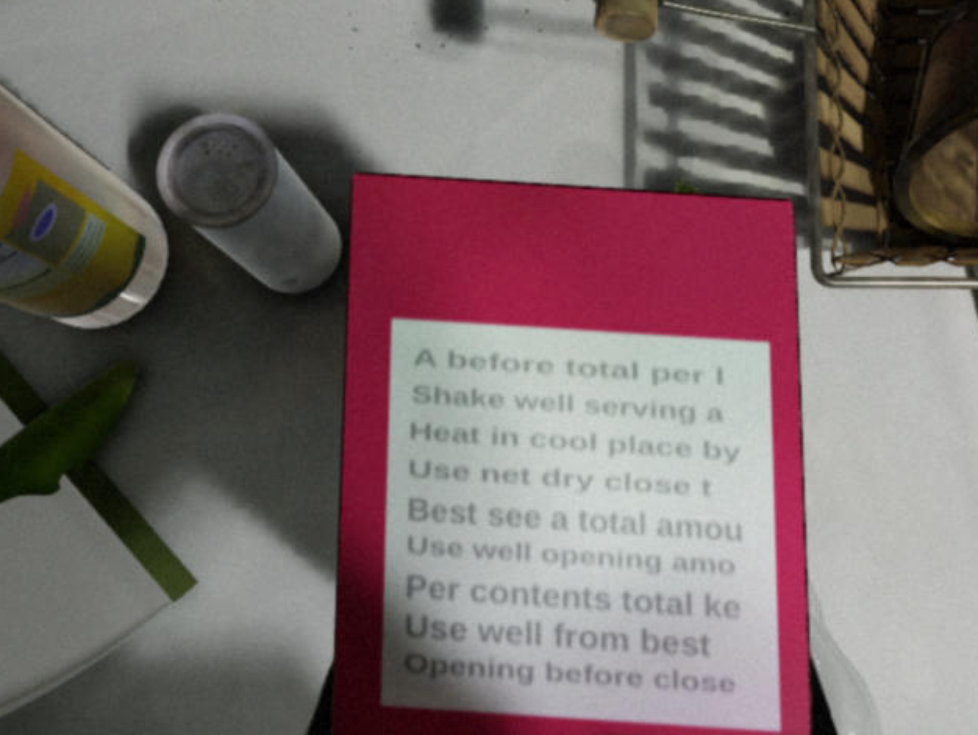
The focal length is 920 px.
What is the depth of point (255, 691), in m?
0.378
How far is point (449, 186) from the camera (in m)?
0.136
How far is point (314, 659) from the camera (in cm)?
38.0
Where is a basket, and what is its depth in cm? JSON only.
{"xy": [621, 24], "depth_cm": 26.8}
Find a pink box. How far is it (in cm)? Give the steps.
Location: (488, 473)
Endpoints: (337, 528), (806, 528)
Size in the image = 806 - 337 = 469 px
Actual size: about 6.6 cm
Distance from the camera = focal length * actual size / size in the image = 920 * 6.6 / 469 = 12.9 cm
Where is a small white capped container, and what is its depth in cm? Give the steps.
Location: (272, 241)
Endpoints: (218, 246), (285, 159)
Size in the image = sqrt((285 - 218)^2 + (246 - 159)^2) = 110 px
Actual size: about 4.0 cm
Distance from the camera = focal length * actual size / size in the image = 920 * 4.0 / 110 = 33.5 cm
